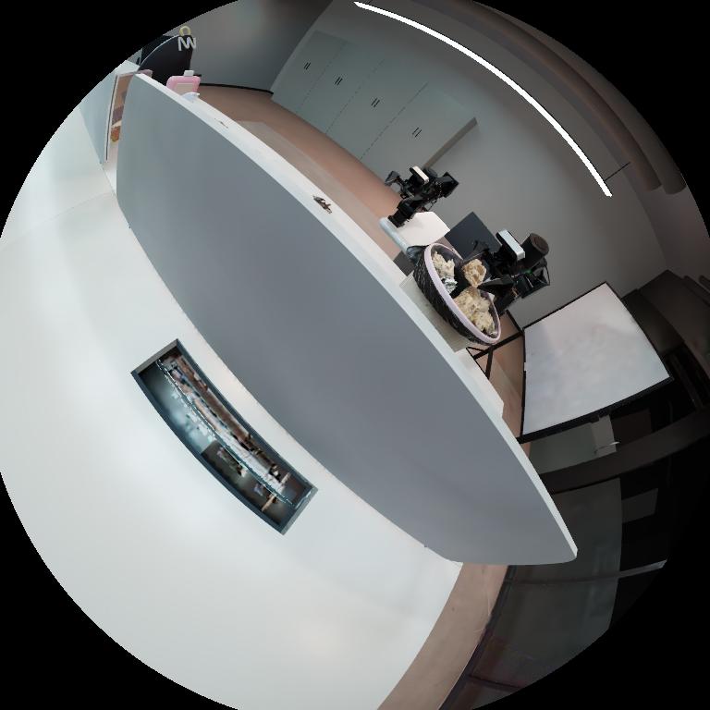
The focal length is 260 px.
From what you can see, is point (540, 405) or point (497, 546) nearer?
point (497, 546)

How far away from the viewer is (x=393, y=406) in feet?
0.775

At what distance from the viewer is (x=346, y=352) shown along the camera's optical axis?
228 millimetres

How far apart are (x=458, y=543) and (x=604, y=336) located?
60.08 inches

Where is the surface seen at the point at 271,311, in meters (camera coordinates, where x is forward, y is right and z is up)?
(0.250, -0.085, 0.045)

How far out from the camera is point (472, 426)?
7.87 inches

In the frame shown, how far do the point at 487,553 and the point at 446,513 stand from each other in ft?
0.623

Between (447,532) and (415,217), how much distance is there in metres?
1.406

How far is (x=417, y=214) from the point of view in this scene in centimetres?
129.9

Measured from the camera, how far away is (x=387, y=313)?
7.22 inches

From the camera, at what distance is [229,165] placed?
0.557 feet

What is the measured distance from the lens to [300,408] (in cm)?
33.2

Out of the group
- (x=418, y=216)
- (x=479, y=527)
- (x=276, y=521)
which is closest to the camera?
(x=479, y=527)

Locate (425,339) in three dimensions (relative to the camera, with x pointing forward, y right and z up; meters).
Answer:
(0.179, 0.050, 0.011)

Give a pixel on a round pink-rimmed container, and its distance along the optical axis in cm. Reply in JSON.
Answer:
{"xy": [438, 284], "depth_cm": 42.7}

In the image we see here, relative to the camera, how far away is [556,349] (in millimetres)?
1356

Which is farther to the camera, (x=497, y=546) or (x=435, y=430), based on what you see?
(x=497, y=546)

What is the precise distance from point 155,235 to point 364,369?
0.408 meters
